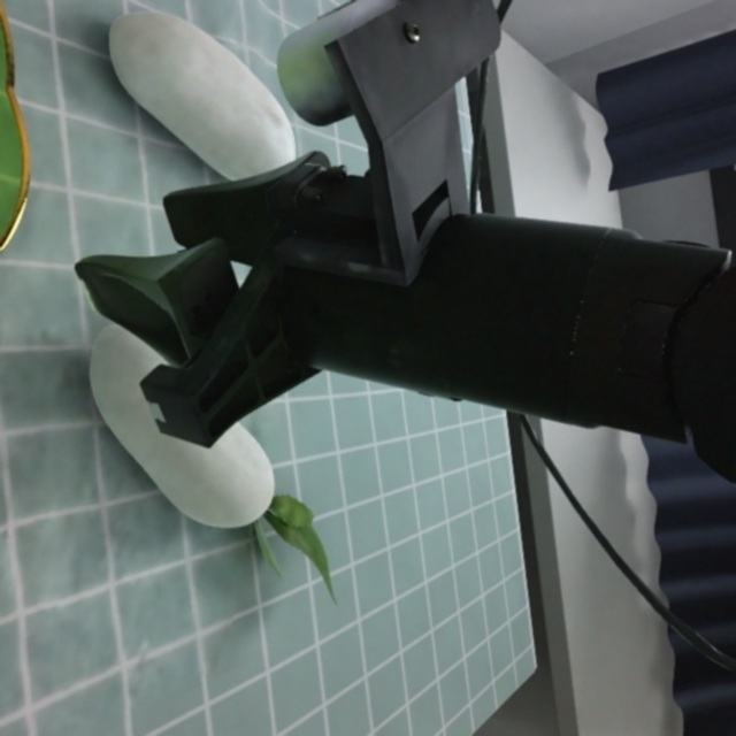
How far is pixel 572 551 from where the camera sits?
3.002ft

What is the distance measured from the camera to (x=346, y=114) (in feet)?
0.620

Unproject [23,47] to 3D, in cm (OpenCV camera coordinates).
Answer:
(-16.7, -15.5, 34.8)

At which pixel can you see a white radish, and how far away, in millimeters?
(147, 41), 362 millimeters

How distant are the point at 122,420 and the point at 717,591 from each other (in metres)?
1.060

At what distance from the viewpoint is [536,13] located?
0.961 metres

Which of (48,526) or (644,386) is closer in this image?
(644,386)

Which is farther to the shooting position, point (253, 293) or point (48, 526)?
point (48, 526)

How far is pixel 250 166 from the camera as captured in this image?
0.420 m

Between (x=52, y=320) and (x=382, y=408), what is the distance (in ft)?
0.917

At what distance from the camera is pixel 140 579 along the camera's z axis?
367 mm

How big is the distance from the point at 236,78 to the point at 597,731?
2.915 feet

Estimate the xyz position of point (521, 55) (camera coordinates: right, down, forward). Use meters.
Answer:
(0.208, -0.423, 0.975)

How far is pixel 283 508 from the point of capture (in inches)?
16.33

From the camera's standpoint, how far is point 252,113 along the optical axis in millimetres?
402

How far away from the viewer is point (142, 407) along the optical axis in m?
0.326

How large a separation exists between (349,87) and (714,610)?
115.8 cm
